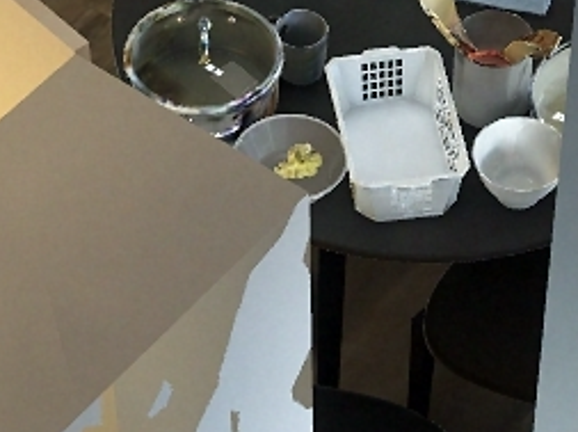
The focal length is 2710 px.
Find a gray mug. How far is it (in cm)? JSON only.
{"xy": [307, 40], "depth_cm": 452.8}
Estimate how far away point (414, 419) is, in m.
4.47
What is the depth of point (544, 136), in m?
4.37
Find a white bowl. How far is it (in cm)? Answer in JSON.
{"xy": [515, 145], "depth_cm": 439.0}
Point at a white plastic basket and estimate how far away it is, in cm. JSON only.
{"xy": [389, 168], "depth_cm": 440.5}
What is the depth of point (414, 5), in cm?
463.8
